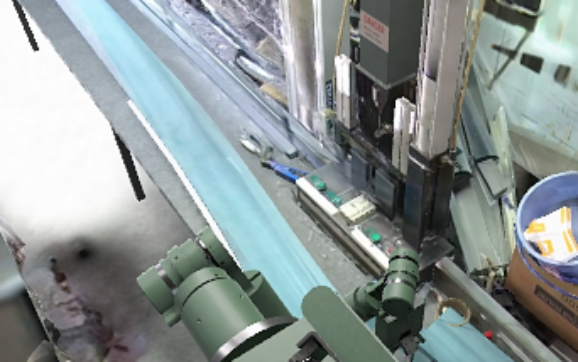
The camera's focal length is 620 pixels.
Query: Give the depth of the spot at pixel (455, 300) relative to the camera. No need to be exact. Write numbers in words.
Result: One hundred forty-seven centimetres.
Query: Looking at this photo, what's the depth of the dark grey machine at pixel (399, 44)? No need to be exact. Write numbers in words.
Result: One hundred thirty-two centimetres.
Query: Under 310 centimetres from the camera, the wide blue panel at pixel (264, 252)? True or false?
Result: True.
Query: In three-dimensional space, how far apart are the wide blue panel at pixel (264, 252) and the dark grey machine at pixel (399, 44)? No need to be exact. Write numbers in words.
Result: Sixty-four centimetres.
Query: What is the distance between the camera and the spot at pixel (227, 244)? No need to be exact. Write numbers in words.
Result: One hundred sixty-six centimetres.
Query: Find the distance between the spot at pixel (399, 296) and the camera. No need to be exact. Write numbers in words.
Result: One hundred one centimetres.
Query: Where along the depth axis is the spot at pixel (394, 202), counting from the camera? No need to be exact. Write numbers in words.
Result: One hundred fifty-six centimetres.
